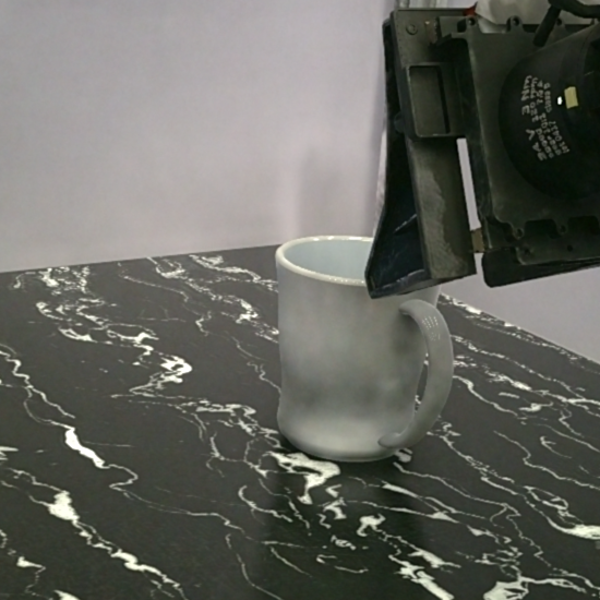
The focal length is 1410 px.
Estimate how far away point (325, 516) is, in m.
0.636
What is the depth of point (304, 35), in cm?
107.3
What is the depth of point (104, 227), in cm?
102.1
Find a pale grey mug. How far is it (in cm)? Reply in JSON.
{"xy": [334, 382], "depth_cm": 67.7}
